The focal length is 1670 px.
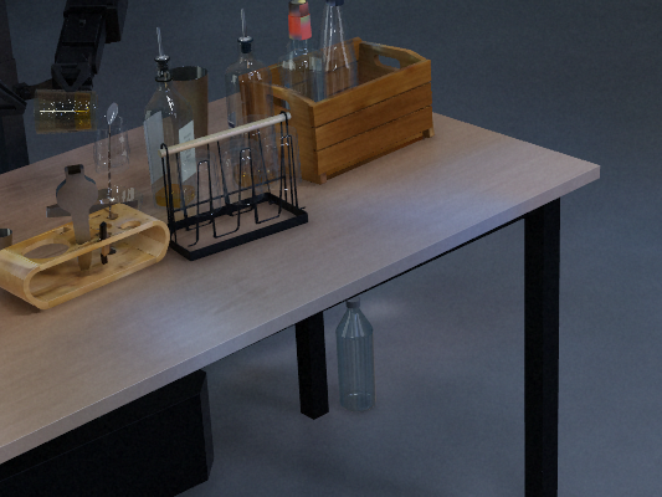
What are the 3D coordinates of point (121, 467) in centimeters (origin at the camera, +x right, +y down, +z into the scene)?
(-41.6, 43.4, 331.0)

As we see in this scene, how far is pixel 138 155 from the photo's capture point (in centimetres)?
313.7

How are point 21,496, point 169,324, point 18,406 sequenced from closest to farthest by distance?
point 18,406 < point 169,324 < point 21,496

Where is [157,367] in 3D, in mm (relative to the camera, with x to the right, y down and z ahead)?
(-249, 170, 2391)

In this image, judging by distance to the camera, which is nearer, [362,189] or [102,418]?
[362,189]

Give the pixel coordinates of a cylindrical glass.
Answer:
[81, 109]

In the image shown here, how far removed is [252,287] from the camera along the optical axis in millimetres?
2608

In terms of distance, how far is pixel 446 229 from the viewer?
9.088ft

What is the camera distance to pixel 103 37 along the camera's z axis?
10.455 feet

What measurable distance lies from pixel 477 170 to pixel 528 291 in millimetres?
255

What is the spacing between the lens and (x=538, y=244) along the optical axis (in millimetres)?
3018

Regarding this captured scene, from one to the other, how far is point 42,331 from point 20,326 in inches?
1.65

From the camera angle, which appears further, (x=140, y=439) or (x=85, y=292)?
(x=140, y=439)

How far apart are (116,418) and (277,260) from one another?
2.541 feet

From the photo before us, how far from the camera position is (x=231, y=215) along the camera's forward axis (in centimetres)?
284.1

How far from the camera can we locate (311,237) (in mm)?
2765

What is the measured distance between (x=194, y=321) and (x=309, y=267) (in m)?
0.240

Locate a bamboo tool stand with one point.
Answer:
(37, 283)

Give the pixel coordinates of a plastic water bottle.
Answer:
(352, 341)

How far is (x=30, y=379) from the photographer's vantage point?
2376mm
